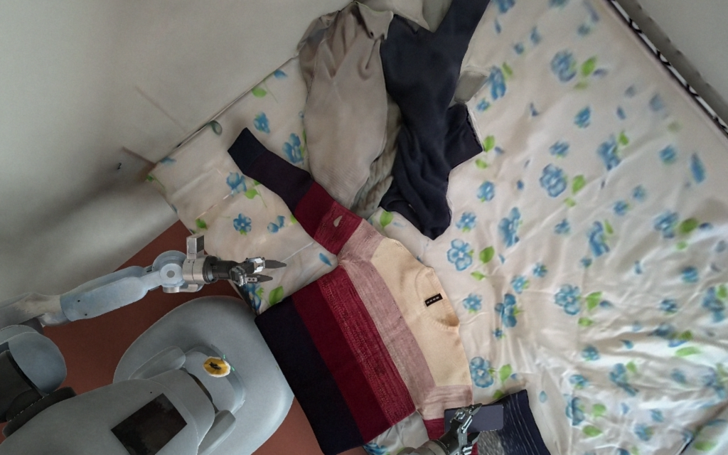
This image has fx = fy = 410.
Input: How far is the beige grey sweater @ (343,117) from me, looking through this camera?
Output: 1.21 m
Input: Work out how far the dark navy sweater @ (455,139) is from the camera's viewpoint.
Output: 1.27 m
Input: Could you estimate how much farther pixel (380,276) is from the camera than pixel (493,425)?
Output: 0.17 m
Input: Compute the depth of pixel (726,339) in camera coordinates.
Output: 1.28 m
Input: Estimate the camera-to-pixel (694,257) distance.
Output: 1.31 m
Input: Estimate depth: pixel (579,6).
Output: 1.34 m
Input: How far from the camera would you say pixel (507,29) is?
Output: 1.32 m
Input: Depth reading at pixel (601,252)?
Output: 1.30 m
